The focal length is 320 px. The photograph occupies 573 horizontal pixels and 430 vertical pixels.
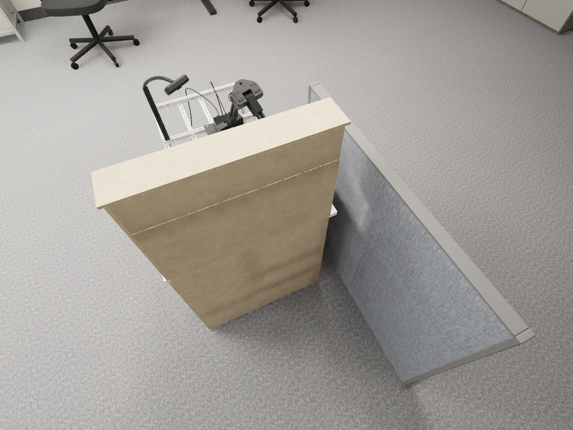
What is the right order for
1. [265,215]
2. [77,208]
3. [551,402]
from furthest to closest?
[77,208] > [551,402] > [265,215]

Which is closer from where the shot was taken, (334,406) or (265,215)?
(265,215)

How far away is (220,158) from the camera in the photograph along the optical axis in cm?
77.0

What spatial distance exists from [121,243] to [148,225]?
1230mm

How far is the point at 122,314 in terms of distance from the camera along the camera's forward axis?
1642 mm

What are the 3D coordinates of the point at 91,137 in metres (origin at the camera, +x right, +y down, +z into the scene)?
(-1.452, -0.574, 2.372)

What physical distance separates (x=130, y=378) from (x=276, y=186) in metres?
1.229

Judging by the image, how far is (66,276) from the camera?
5.787 ft

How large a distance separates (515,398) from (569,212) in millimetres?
1205

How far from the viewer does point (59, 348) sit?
61.31 inches

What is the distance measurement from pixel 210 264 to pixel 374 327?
88.2 centimetres

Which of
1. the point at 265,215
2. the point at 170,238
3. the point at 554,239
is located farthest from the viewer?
the point at 554,239

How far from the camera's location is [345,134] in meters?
1.094

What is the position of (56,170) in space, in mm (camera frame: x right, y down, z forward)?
(-1586, -307, 2199)

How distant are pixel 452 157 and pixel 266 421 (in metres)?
1.959

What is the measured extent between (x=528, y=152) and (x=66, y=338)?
9.925ft

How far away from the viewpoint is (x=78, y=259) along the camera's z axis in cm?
182.1

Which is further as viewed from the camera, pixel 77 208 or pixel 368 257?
pixel 77 208

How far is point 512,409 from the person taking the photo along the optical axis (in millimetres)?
1383

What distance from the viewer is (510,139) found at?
7.473ft

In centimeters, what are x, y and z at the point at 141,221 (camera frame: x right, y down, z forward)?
(-35.9, 1.5, 78.8)

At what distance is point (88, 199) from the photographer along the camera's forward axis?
205.7 cm

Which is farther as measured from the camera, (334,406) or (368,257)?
(334,406)
